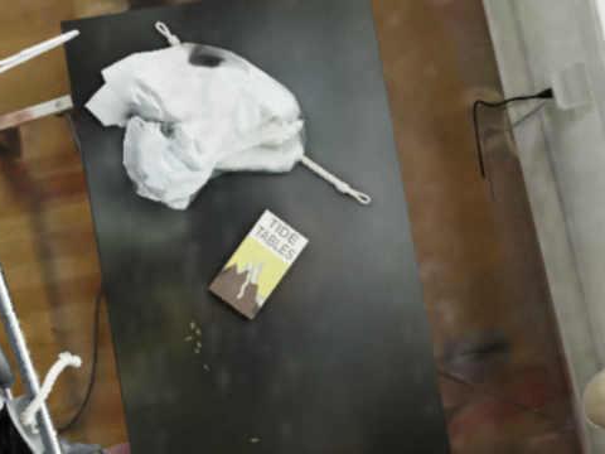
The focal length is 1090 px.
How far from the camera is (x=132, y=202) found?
1.88 m

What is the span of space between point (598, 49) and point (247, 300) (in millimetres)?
722

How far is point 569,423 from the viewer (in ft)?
8.03

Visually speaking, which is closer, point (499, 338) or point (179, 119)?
point (179, 119)

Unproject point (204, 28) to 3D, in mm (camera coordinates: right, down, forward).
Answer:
(-173, -352, 1924)

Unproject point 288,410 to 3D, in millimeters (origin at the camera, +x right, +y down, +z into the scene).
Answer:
(-25, 321, 1900)

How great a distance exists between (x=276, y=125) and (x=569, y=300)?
87.2 cm

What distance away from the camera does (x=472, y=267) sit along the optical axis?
243.9cm

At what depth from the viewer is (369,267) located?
1940 millimetres

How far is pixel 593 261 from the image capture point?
2217 mm

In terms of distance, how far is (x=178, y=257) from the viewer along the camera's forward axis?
6.197 feet

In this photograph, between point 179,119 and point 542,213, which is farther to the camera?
point 542,213

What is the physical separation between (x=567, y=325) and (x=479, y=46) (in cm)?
66.0

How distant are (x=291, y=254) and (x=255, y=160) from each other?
17.6cm

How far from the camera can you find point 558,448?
8.008 feet

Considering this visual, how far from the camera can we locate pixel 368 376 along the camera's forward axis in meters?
1.93

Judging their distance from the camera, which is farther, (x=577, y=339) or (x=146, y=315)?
(x=577, y=339)

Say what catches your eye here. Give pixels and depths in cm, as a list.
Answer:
- white cloth [193,92]: 185.6 cm
- white clothes hanger [23,53]: 159.0 cm
- book [266,246]: 189.5 cm
- short white rope [306,160]: 192.5 cm
